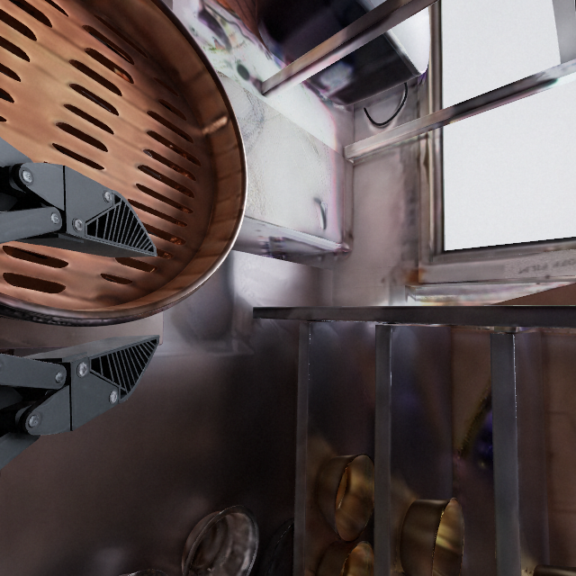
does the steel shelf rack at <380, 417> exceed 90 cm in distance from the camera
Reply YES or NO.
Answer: NO.
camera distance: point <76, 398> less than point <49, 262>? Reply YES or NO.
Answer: YES.
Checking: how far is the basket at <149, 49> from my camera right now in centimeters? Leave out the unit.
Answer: 24.0
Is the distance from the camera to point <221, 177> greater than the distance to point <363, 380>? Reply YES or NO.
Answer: NO.
